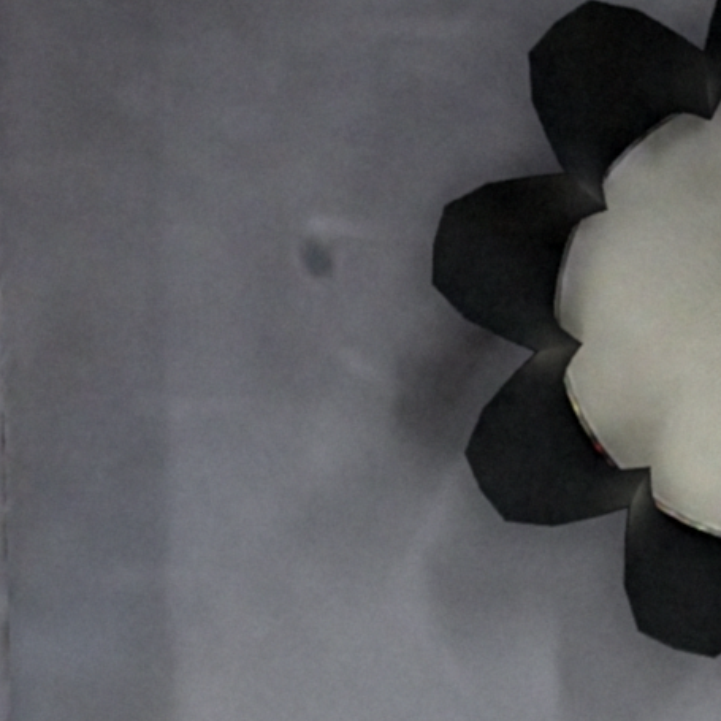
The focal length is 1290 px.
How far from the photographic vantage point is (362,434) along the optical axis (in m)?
0.143

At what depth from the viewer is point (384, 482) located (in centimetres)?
14.3

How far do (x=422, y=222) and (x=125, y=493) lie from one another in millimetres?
45

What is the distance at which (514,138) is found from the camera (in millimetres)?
139

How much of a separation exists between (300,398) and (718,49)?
5.8cm

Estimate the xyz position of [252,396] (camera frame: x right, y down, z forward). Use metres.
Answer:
(-0.012, 0.004, 0.145)

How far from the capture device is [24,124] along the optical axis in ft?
0.492

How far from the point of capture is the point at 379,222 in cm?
14.2

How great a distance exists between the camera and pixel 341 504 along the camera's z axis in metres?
0.144

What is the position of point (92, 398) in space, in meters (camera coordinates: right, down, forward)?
(-0.029, 0.004, 0.149)

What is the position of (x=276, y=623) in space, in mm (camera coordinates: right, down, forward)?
(-9, 29, 145)

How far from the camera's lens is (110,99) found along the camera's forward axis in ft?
0.485

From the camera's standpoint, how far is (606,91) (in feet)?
0.410

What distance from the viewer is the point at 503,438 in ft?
0.404
